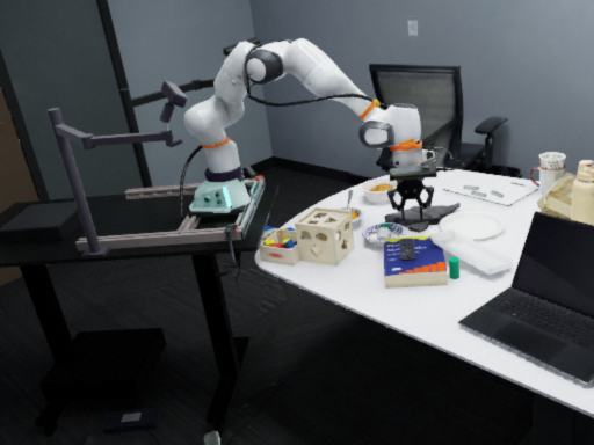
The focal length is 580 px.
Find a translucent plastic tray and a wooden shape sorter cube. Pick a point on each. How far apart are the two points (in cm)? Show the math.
Translucent plastic tray: at (460, 248), depth ~ 182.6 cm
Wooden shape sorter cube: at (309, 234), depth ~ 197.8 cm
Difference across the image ~ 46.9 cm
Depth difference = 197.8 - 182.6 = 15.2 cm
Total distance = sqrt(difference across the image**2 + depth difference**2) = sqrt(46.9**2 + 15.2**2) = 49.3 cm
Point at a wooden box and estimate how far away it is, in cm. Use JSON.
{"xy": [272, 255], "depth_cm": 196.3}
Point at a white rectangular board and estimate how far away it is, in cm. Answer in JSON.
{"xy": [486, 187], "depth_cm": 229.8}
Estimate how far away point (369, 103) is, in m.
1.800
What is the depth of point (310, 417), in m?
2.364
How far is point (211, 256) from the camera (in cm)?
229.4
